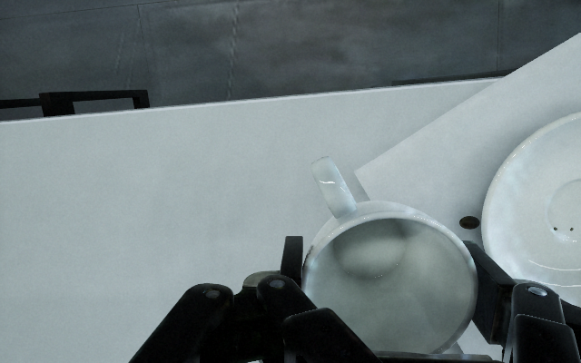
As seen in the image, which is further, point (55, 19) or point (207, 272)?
point (55, 19)

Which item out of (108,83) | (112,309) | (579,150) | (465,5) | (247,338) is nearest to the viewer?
(247,338)

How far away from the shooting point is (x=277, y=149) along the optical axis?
0.775ft

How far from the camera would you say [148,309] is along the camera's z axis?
26.6cm

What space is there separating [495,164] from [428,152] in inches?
1.54

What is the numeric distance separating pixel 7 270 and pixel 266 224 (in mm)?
178

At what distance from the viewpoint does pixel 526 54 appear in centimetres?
101.8

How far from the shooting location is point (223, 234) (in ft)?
0.822

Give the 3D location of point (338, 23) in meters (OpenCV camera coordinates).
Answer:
(0.123, -0.409, 1.021)

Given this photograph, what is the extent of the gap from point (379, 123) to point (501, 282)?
124 mm

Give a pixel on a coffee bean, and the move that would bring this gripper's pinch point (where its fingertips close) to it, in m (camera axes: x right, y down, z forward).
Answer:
(468,222), offset (0.070, -0.006, 0.067)

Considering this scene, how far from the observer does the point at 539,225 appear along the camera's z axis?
0.231 metres

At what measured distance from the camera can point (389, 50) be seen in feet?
3.381

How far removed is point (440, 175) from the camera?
23.2 centimetres

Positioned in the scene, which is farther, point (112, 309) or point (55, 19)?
point (55, 19)

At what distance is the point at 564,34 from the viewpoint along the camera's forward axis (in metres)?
1.002

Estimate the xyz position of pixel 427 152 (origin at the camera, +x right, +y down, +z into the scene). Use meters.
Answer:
(0.079, -0.017, 0.230)

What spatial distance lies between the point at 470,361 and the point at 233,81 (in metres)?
1.045
